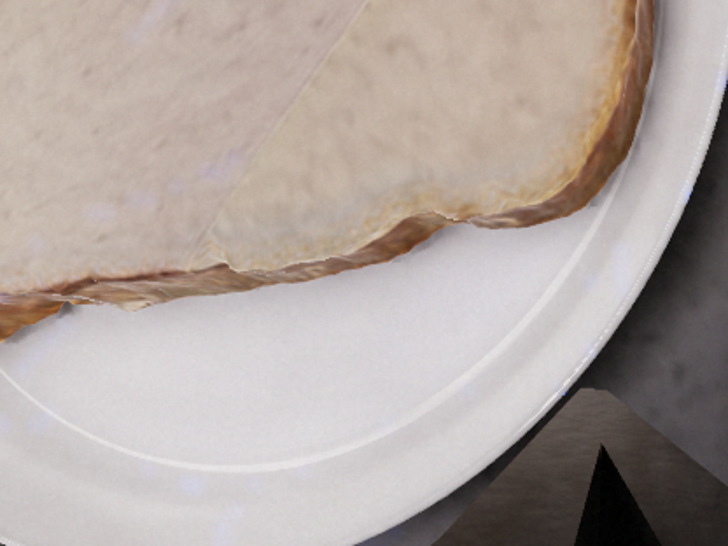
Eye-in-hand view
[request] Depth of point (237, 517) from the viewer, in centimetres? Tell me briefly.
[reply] Roughly 17.4 cm.
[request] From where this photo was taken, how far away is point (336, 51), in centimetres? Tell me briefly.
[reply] It's about 15.9 cm away.
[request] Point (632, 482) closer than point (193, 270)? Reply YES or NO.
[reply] YES.
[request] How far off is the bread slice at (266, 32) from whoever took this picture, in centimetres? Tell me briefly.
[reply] The camera is 16.5 cm from the bread slice at (266, 32).
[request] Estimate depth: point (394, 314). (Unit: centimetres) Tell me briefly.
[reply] 17.1 cm, roughly.
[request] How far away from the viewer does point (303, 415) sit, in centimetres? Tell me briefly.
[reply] It's 17.8 cm away.
